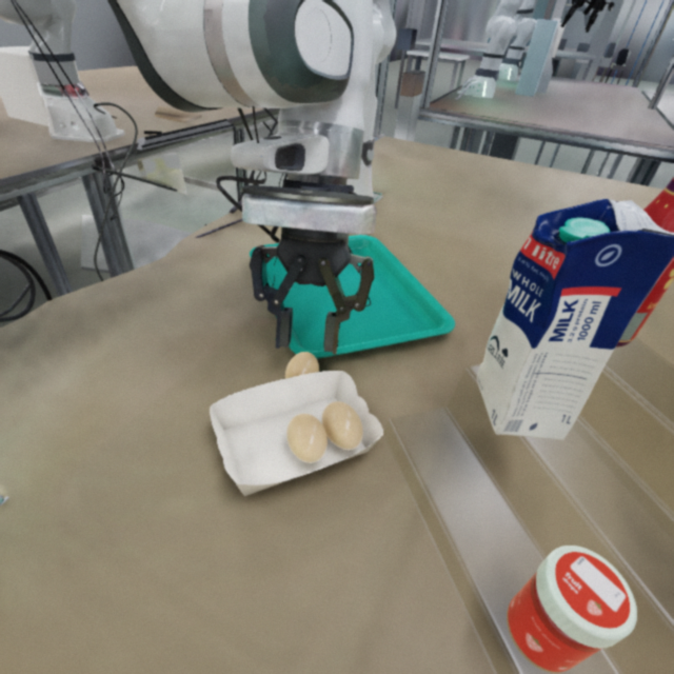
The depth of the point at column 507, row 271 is eighty-three centimetres.
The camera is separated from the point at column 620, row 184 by one hundred thirty-four centimetres.
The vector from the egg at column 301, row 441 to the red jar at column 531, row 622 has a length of twenty-four centimetres.
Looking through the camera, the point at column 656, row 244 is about twenty-eight centimetres away.
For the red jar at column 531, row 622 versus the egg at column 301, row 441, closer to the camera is the red jar.
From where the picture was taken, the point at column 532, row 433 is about thirty-eight centimetres away.
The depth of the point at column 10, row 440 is forty-five centimetres.
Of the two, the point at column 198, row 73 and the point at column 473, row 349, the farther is the point at column 473, row 349.
